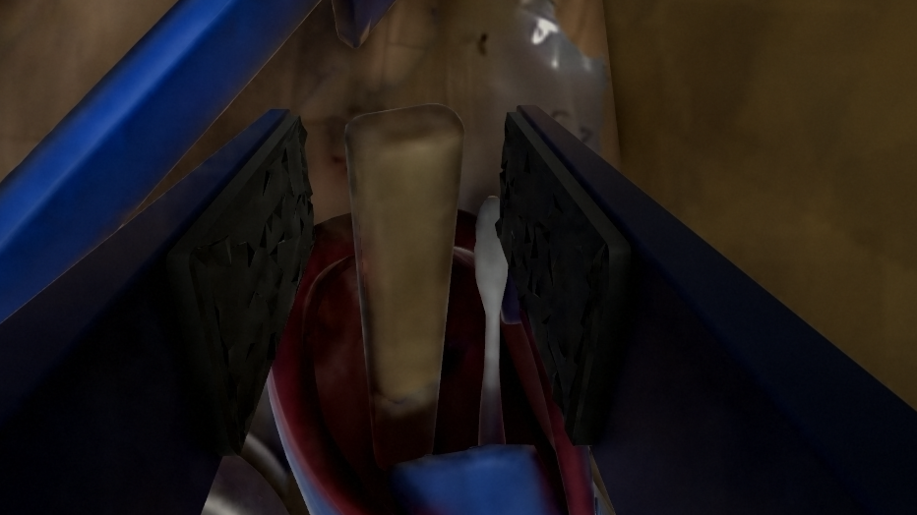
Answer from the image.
Measured against the claw, the spot at (664, 29) lies right.
Aligning the TCP with the spot at (145, 45) requires a shift to the left.
In the gripper's frame, the spot at (145, 45) sits relative to its pointing line, up or down, at 2 cm up.
Your fingertips get to the spot at (496, 200) if you move the hand 2 cm to the right, 1 cm down and 1 cm forward.
Along the gripper's pointing direction, the spot at (664, 29) lies ahead of the fingertips by 11 cm.
